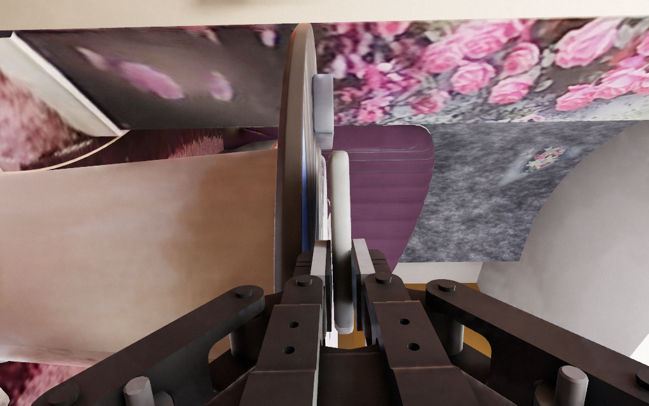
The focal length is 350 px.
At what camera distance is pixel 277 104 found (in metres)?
0.694

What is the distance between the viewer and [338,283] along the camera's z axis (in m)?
0.142

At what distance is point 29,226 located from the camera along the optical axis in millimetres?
295

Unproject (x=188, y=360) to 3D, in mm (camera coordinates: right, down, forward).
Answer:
(-33, 38, 86)

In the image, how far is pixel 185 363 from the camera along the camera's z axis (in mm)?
86

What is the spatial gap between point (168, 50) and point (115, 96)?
7.39 inches

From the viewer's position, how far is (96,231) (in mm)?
288

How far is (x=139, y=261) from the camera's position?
277 millimetres

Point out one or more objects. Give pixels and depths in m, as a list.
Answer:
- beige cord (77, 158): 0.724 m
- white case (336, 160): 0.139 m

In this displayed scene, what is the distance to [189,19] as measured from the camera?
518 mm

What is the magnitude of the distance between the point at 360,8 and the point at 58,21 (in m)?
0.445

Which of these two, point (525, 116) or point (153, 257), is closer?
point (153, 257)

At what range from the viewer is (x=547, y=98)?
0.684 meters

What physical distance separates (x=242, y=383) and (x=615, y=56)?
2.487 ft

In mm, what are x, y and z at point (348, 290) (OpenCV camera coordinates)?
(10, 35, 143)

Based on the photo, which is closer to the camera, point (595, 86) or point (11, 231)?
point (11, 231)

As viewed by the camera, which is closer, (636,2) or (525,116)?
(636,2)

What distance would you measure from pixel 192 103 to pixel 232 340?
0.666 m
